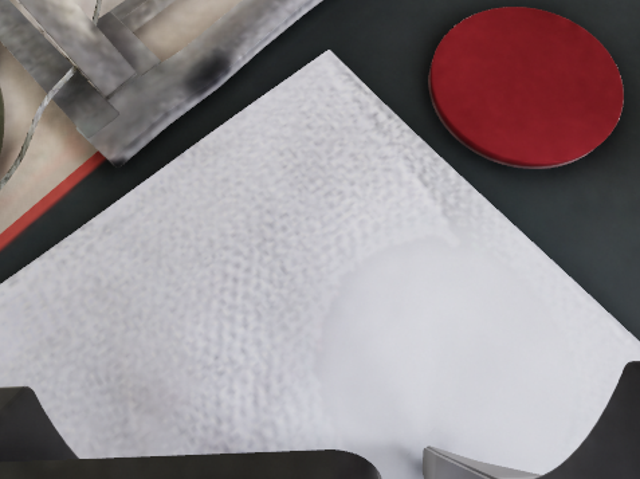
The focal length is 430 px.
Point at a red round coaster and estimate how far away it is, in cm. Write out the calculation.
Pixel: (561, 97)
Edge pixels: (433, 57), (618, 119)
Apparent span = √((618 − 433)² + (119 − 57)²) = 195 px
Actual span ≈ 8.5 cm
Distance = focal length × actual span / apparent span = 430 × 8.5 / 195 = 18.7 cm
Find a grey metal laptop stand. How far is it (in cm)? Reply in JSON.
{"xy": [148, 101], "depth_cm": 19.2}
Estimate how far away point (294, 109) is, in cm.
19.7
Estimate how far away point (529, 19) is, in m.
0.21
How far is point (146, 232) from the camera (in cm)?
17.9
